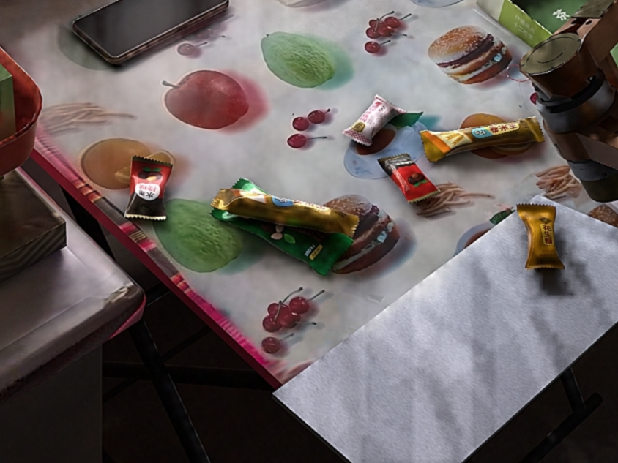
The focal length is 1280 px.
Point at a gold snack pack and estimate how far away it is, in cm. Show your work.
Location: (263, 208)
Endpoints: (215, 197), (357, 226)
Size in pixels = sqrt((357 - 215)^2 + (226 - 197)^2) = 145 px
Actual size: about 14.1 cm
Depth = focal length * actual size / size in pixels = 1280 * 14.1 / 145 = 124.5 cm
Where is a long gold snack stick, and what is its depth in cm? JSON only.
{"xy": [488, 137], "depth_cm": 139.4}
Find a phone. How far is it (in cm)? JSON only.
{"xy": [176, 14], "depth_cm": 144.4}
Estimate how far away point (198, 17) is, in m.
1.447
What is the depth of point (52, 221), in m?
1.182
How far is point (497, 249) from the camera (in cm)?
130.6
